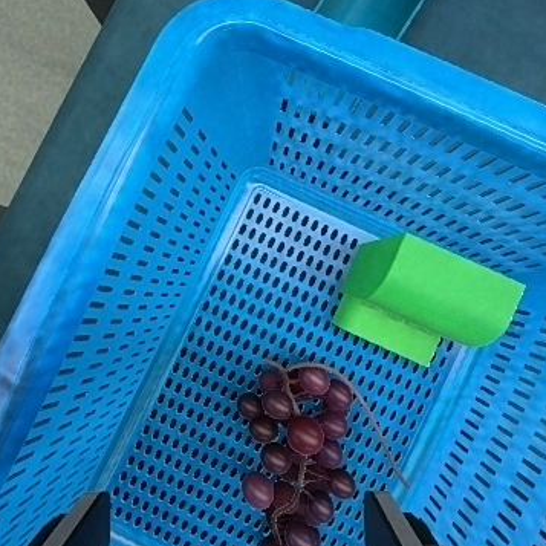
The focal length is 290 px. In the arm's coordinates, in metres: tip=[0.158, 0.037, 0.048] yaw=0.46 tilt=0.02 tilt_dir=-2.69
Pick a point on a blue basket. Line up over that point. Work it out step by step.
Blue basket: at (251, 40)
Going straight down, the gripper lands at: (248, 395)
Error right in the image ≈ 0.005 m
Error up in the image ≈ 0.170 m
Image right, in the arm's axes = (cos(yaw), sin(yaw)) = (cos(0.46), sin(0.46)) = (0.896, 0.444)
Image up, in the arm's axes = (-sin(yaw), cos(yaw)) = (-0.444, 0.896)
Move = error right × image right + error up × image up = 0.005 × (0.896, 0.444) + 0.170 × (-0.444, 0.896) = (-0.071, 0.155) m
Target = tip + move = (0.158, 0.037) + (-0.071, 0.155) = (0.087, 0.192) m
Length of the move = √((-0.071)² + 0.155²) = 0.170 m
Lined up before the move (within 0.02 m)? 0.170 ≥ 0.02, so no
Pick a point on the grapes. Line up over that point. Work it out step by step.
Grapes: at (289, 528)
Going straight down, the gripper lands at: (248, 395)
Error right in the image ≈ 0.025 m
Error up in the image ≈ -0.078 m
Image right, in the arm's axes = (cos(yaw), sin(yaw)) = (cos(0.46), sin(0.46)) = (0.896, 0.444)
Image up, in the arm's axes = (-sin(yaw), cos(yaw)) = (-0.444, 0.896)
Move = error right × image right + error up × image up = 0.025 × (0.896, 0.444) + (-0.078) × (-0.444, 0.896) = (0.057, -0.059) m
Target = tip + move = (0.158, 0.037) + (0.057, -0.059) = (0.215, -0.022) m
Length of the move = √(0.057² + (-0.059)²) = 0.082 m
Lined up before the move (within 0.02 m)? 0.082 ≥ 0.02, so no
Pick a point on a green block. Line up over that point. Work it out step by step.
Green block: at (395, 289)
Going straight down, the gripper lands at: (248, 395)
Error right in the image ≈ 0.074 m
Error up in the image ≈ 0.070 m
Image right, in the arm's axes = (cos(yaw), sin(yaw)) = (cos(0.46), sin(0.46)) = (0.896, 0.444)
Image up, in the arm's axes = (-sin(yaw), cos(yaw)) = (-0.444, 0.896)
Move = error right × image right + error up × image up = 0.074 × (0.896, 0.444) + 0.070 × (-0.444, 0.896) = (0.035, 0.096) m
Target = tip + move = (0.158, 0.037) + (0.035, 0.096) = (0.193, 0.133) m
Length of the move = √(0.035² + 0.096²) = 0.102 m
Lined up before the move (within 0.02 m)? 0.102 ≥ 0.02, so no
